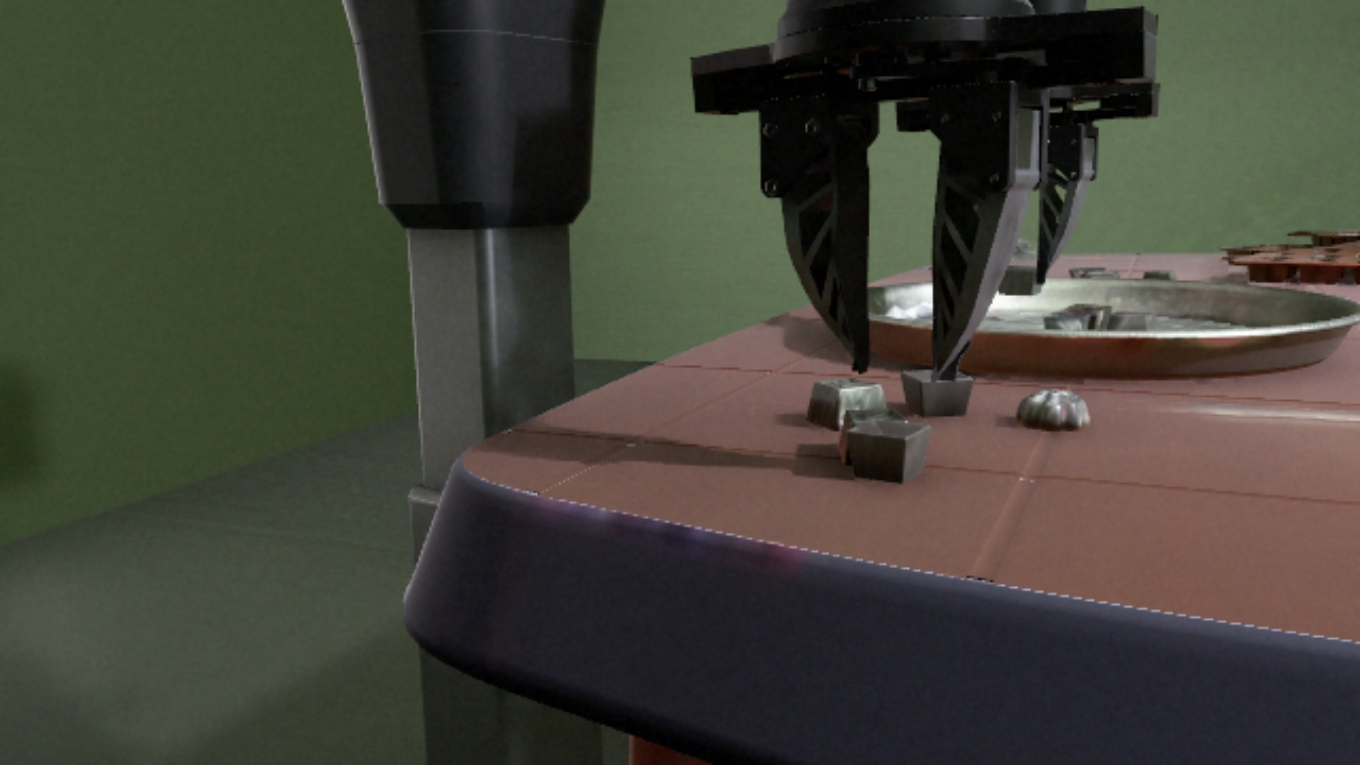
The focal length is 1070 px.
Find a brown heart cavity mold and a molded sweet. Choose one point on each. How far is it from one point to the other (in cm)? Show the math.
Brown heart cavity mold: pixel (1276, 264), depth: about 93.7 cm
Molded sweet: pixel (880, 457), depth: about 34.8 cm
Gap in the image plane: about 47.3 cm
Depth gap = 93.7 - 34.8 = 58.9 cm
Distance = sqrt(gap in the image plane^2 + depth gap^2) = sqrt(47.3^2 + 58.9^2) = 75.5 cm
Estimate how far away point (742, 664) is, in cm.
28.8
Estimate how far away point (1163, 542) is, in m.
0.29
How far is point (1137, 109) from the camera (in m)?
0.59
